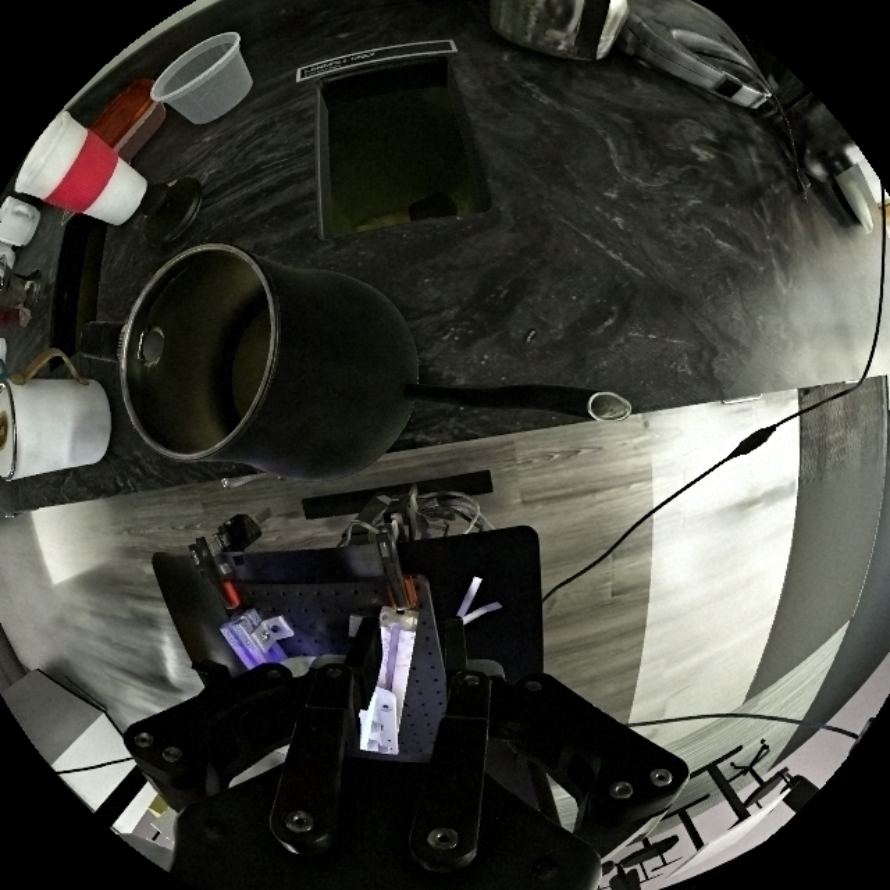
I'm trying to aim at the white mug located at (75, 435) — tell me the sideways and up/down shift.
[A] right by 34cm, up by 9cm [B] left by 34cm, up by 9cm [C] left by 34cm, down by 9cm [D] right by 34cm, down by 9cm
B
Gripper needs to face the spot at (540, 416). What's the shift across and up/down?
[A] right by 8cm, up by 10cm [B] right by 8cm, down by 10cm [C] left by 8cm, down by 10cm [D] left by 8cm, up by 10cm
A
Need to align with the spot at (769, 303): what's my horizontal and vertical correction?
[A] right by 36cm, down by 23cm [B] left by 36cm, down by 23cm [C] left by 36cm, up by 23cm [D] right by 36cm, up by 23cm
D
Compared with the jaws, is the spot at (488, 420) on the left or the right?
[A] left [B] right
B
In the approach direction, what's the distance between the fingertips and the spot at (488, 420)?
[A] 8cm [B] 12cm
B
Along the gripper's pointing direction, would the white mug located at (75, 435) lie beyond a 3.9cm advance?
[A] Yes [B] No
A
How much should the hand move up or down, in its own frame, to line up with the spot at (488, 420)?
[A] down by 10cm [B] up by 10cm
B
